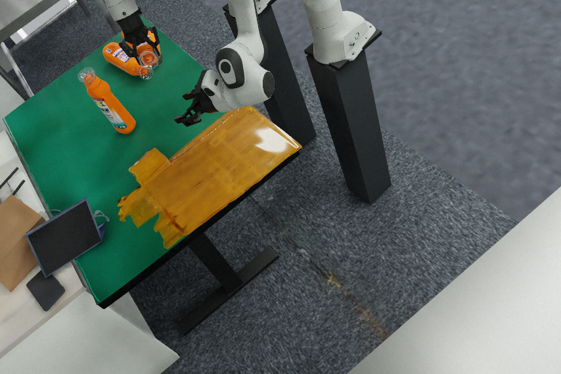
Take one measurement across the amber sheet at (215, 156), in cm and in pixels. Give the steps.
Real size ≈ 57.8 cm
Endpoints: (132, 219), (267, 118)
Size in pixels = √((267 - 132)² + (219 - 118)²) = 169 px
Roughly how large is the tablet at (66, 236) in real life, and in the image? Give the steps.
Real size ≈ 22.9 cm
Endpoints: (34, 256), (95, 219)
Size in pixels = √((95 - 34)² + (256 - 219)²) = 71 px
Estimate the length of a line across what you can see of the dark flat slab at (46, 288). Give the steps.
Real size ≈ 9.0 cm
Endpoints: (34, 298), (57, 280)
Size in pixels = √((57 - 34)² + (298 - 280)²) = 29 px
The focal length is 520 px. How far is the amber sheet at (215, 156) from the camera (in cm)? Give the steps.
Distance = focal length × real size / size in pixels = 520 × 57.8 / 169 = 177.8 cm
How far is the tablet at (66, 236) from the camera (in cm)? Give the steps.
Distance = focal length × real size / size in pixels = 520 × 22.9 / 71 = 167.7 cm
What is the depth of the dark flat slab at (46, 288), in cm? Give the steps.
Distance = focal length × real size / size in pixels = 520 × 9.0 / 29 = 161.4 cm
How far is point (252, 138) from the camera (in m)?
1.766
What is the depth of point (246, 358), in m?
2.147
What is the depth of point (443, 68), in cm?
268.1
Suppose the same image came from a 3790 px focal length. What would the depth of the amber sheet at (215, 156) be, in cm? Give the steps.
Distance = focal length × real size / size in pixels = 3790 × 57.8 / 169 = 1296.2 cm
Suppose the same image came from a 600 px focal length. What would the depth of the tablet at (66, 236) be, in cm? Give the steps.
Distance = focal length × real size / size in pixels = 600 × 22.9 / 71 = 193.5 cm
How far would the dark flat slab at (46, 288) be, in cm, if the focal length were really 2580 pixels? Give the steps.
Distance = focal length × real size / size in pixels = 2580 × 9.0 / 29 = 800.7 cm
